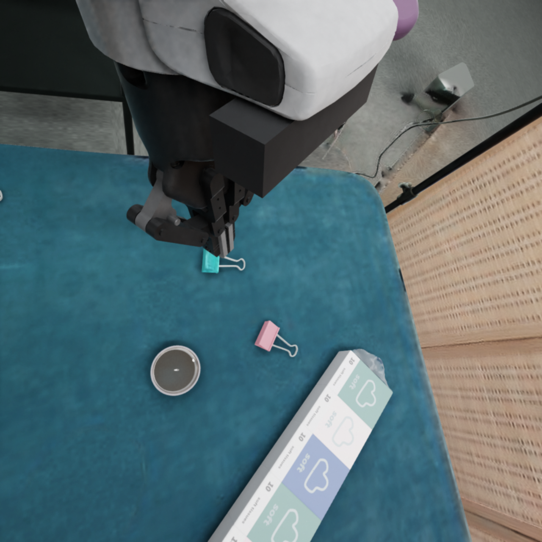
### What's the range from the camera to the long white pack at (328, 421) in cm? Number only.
37.6

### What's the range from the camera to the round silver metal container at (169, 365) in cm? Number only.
35.5

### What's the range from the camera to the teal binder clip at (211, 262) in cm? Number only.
40.0

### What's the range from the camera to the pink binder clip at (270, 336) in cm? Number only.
40.2

